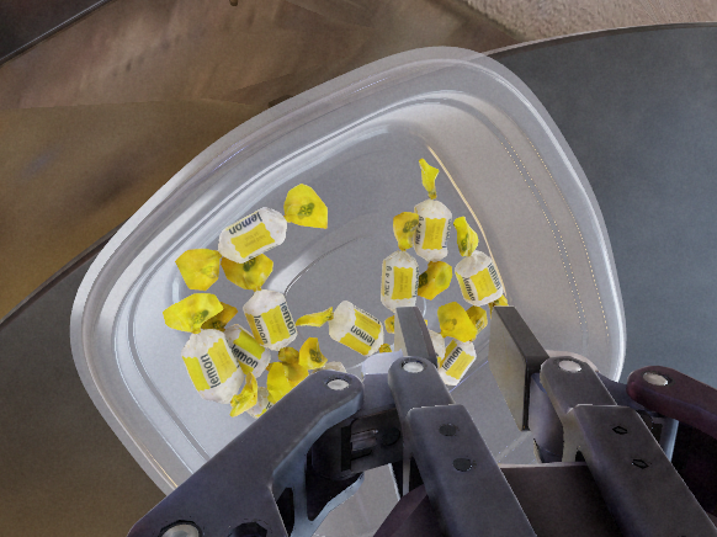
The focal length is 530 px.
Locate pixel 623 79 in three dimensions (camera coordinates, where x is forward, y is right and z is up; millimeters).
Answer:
(225, 115, 82)

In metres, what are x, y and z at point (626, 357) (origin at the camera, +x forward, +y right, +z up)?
(0.279, 0.143, -0.048)

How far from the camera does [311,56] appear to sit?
2.911ft

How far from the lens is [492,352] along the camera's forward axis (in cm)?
16.7

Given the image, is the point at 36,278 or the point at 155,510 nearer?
the point at 155,510

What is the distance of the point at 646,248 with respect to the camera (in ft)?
0.847

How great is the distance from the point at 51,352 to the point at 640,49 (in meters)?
0.270

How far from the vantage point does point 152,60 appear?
0.835 meters

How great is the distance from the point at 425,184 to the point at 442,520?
0.148 meters

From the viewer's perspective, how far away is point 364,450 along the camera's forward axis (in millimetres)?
118

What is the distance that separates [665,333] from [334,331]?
187mm

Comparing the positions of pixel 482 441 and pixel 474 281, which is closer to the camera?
pixel 482 441

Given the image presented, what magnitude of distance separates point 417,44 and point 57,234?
0.689 meters

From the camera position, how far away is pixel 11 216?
859 millimetres

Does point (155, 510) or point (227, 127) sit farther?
point (227, 127)

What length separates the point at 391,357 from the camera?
13.9 centimetres

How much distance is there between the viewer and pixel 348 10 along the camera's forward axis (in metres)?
0.878
